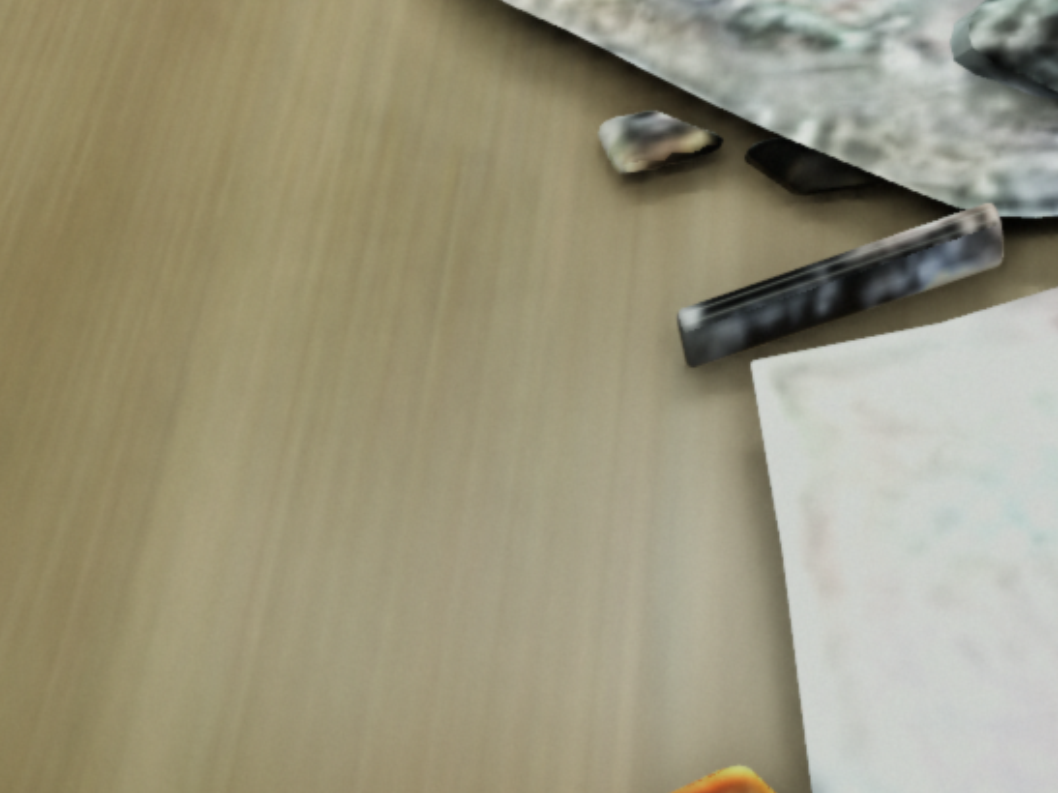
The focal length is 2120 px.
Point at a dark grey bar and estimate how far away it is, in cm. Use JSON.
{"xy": [852, 279], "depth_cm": 37.2}
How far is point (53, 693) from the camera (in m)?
0.363
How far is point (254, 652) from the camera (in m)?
0.360
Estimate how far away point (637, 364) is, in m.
0.384
